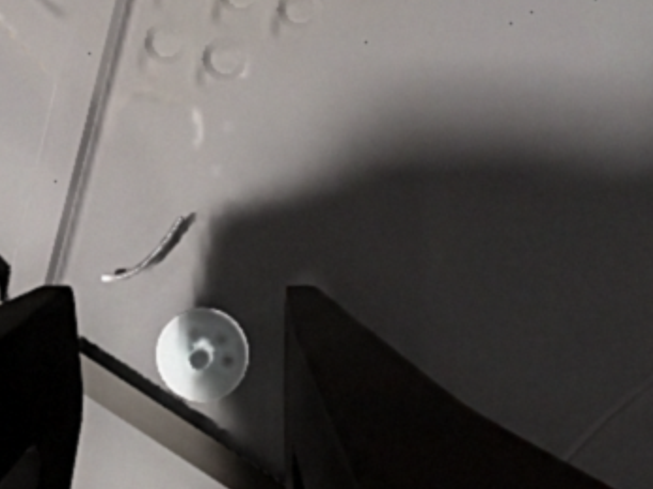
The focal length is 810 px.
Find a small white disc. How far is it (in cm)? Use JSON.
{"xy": [196, 337], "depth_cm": 9.9}
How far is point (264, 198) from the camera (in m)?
0.101
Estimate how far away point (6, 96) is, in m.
0.104
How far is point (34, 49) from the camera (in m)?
0.103
